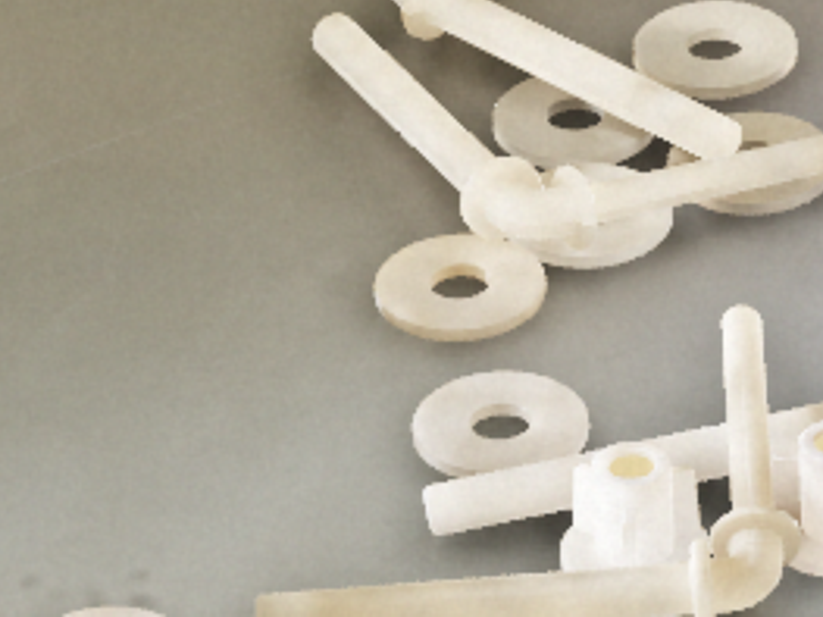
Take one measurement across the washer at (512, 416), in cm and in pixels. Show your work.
True size ≈ 2.9 cm
Edges: (413, 438), (581, 402)
Size in pixels = √((581 − 413)² + (438 − 402)²) = 172 px
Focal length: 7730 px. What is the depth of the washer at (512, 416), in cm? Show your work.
Distance = focal length × true size / size in pixels = 7730 × 2.9 / 172 = 130.3 cm
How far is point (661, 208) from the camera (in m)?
1.309
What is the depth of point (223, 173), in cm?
133.6
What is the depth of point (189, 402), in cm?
127.8
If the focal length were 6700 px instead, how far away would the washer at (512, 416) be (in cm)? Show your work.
Distance = focal length × true size / size in pixels = 6700 × 2.9 / 172 = 113.0 cm
